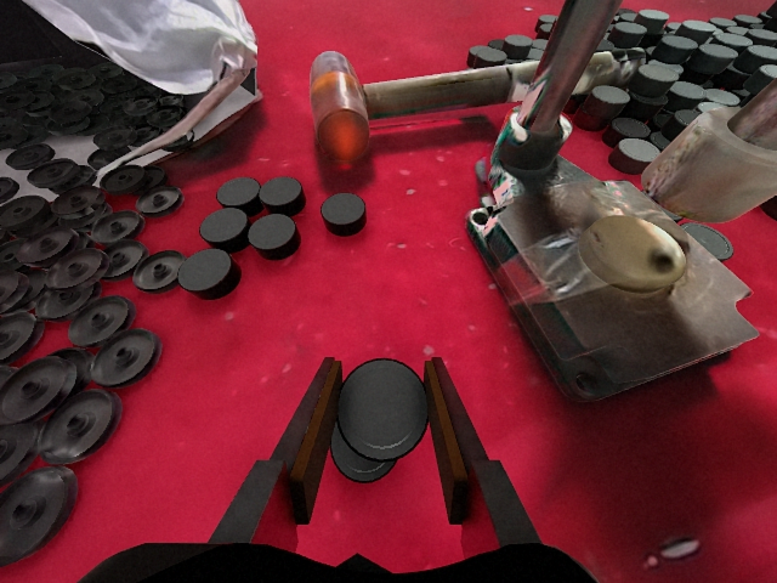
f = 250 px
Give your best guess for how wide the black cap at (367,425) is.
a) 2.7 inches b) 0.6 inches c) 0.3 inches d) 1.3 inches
d) 1.3 inches
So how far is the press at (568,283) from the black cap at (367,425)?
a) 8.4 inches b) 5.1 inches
b) 5.1 inches
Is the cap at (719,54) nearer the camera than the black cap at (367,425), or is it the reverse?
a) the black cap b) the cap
a) the black cap
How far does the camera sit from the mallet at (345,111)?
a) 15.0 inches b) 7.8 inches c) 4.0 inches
b) 7.8 inches
